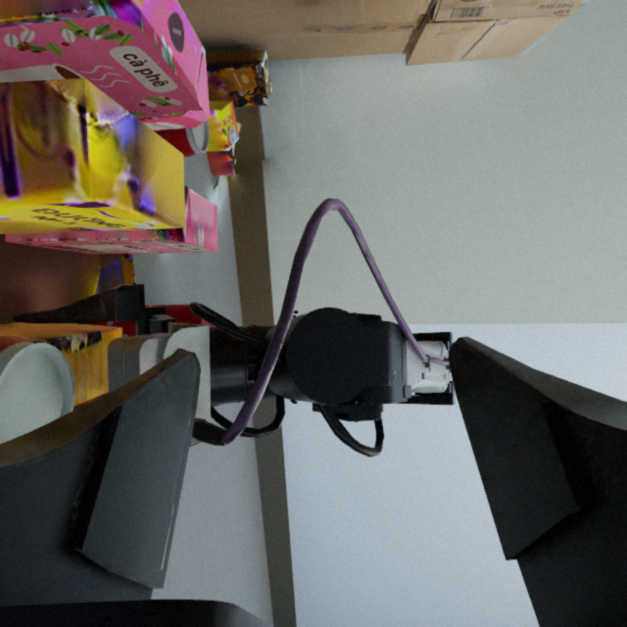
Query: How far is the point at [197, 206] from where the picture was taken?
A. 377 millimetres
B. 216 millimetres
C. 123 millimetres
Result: A.
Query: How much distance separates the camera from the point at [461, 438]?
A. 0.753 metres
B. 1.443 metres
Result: B.
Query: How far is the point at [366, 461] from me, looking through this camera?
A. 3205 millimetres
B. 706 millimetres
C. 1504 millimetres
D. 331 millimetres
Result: C.
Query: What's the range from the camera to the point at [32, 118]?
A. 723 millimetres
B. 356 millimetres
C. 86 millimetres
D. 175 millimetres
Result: D.
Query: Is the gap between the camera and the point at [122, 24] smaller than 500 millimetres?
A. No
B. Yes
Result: B.
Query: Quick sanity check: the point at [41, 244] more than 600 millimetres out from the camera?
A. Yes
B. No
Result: B.
